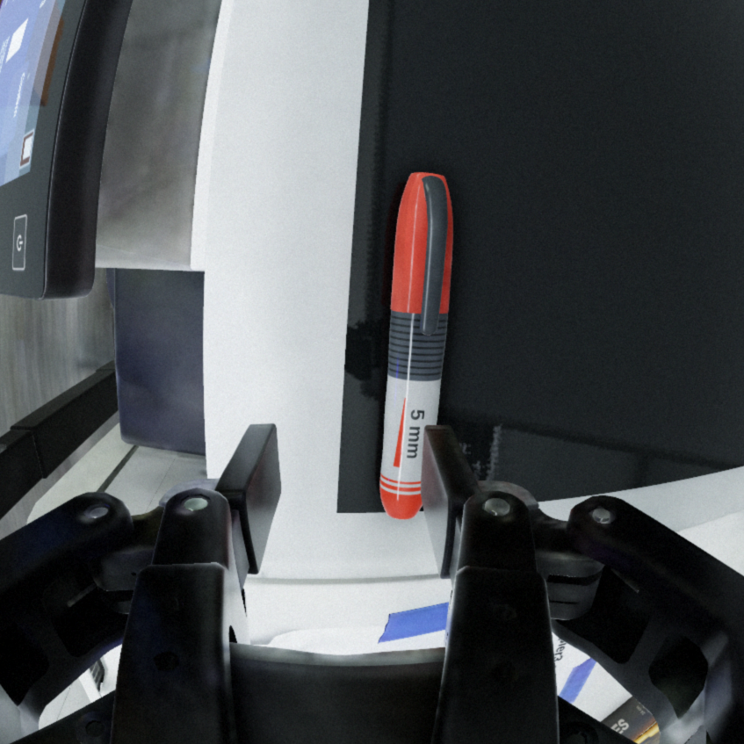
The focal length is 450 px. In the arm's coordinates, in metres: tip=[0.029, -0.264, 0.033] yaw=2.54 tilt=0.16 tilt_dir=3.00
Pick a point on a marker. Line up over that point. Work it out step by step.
Marker: at (402, 422)
Spot straight below the gripper: (333, 395)
Offset right in the image: about 0.025 m
Offset up in the image: about -0.007 m
Image right, in the arm's axes = (cos(yaw), sin(yaw)) = (cos(2.54), sin(2.54)) = (-0.824, 0.566)
Image up, in the arm's axes = (-sin(yaw), cos(yaw)) = (-0.566, -0.824)
Move = offset right * image right + offset up * image up = 0.025 * (-0.824, 0.566) + (-0.007) * (-0.566, -0.824) = (-0.017, 0.020) m
Target = tip + move = (0.029, -0.264) + (-0.017, 0.020) = (0.012, -0.244) m
Length of the move = sqrt((-0.017)^2 + 0.020^2) = 0.026 m
Lined up already (within 0.02 m)? 0.026 >= 0.02, so no
